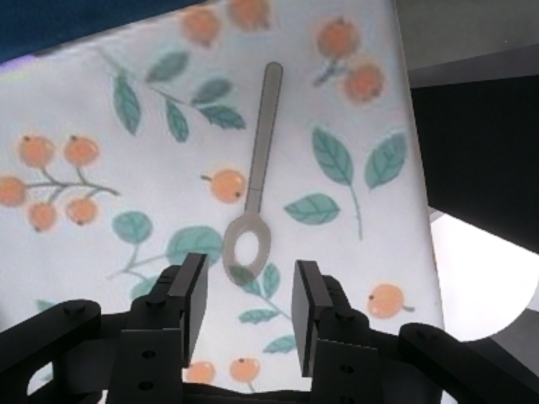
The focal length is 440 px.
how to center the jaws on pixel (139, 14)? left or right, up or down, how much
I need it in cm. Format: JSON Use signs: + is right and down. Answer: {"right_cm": -6.3, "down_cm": -10.7}
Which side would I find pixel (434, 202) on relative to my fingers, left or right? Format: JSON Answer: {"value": "right"}
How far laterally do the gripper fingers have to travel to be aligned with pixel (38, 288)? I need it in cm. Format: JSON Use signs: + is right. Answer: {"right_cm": -12.9}
